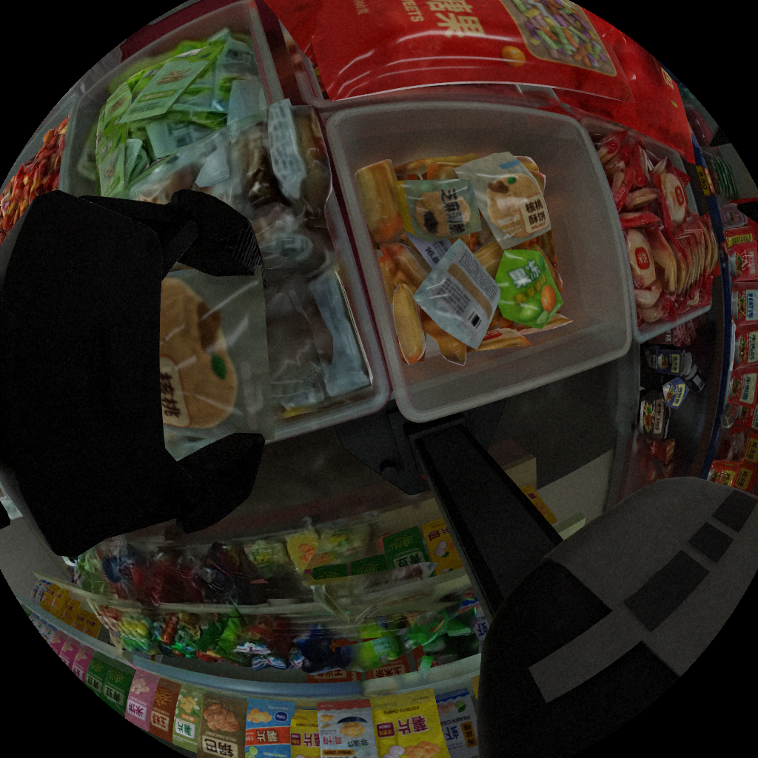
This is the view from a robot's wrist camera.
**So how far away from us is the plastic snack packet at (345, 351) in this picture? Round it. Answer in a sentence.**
Relative to the camera, the plastic snack packet at (345, 351) sits at a depth of 22 cm.

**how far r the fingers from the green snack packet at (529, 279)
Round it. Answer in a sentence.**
The distance from the fingertips to the green snack packet at (529, 279) is 30 cm.

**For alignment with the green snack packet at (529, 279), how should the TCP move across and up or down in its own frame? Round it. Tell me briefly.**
It's 24 cm to the right and 9 cm up.

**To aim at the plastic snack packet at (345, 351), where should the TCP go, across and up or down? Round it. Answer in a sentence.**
In the plane at right angles to the fingers, the tool must move to align with the plastic snack packet at (345, 351) by 5 cm to the right and 0 cm up.

